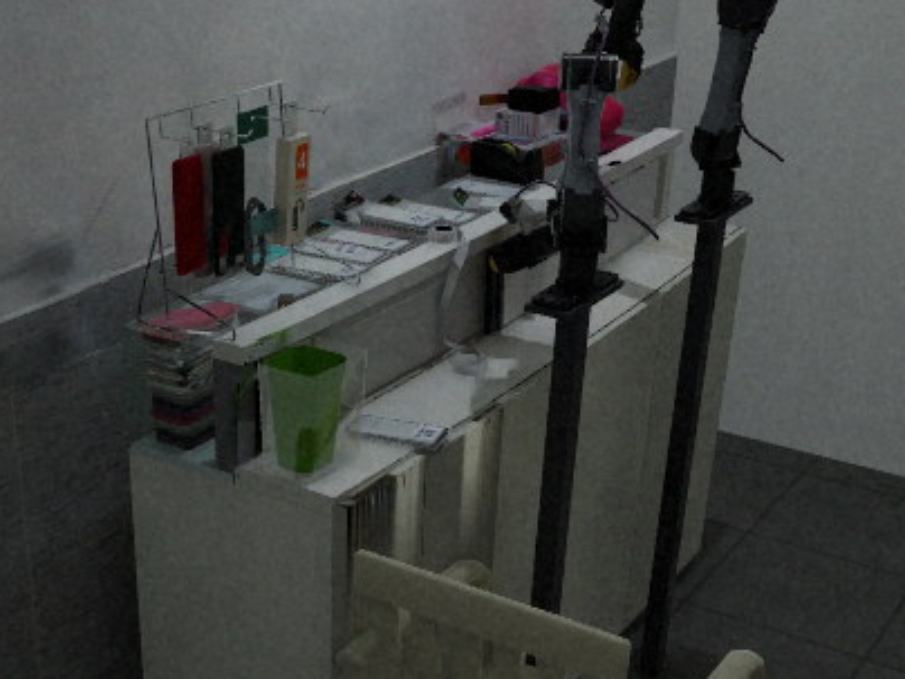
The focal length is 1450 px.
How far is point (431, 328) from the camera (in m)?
2.70
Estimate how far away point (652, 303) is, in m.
3.03
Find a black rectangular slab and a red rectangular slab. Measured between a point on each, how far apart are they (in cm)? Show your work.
Black rectangular slab: at (231, 218), depth ≈ 225.7 cm
Red rectangular slab: at (184, 191), depth ≈ 217.4 cm
Gap across the image ≈ 7.1 cm
Depth gap = 225.7 − 217.4 = 8.3 cm
Distance = √(gap across the image² + depth gap²) = √(7.1² + 8.3²) = 10.9 cm
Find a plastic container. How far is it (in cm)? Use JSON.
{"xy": [330, 408], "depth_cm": 221.5}
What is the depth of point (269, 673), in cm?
244.5
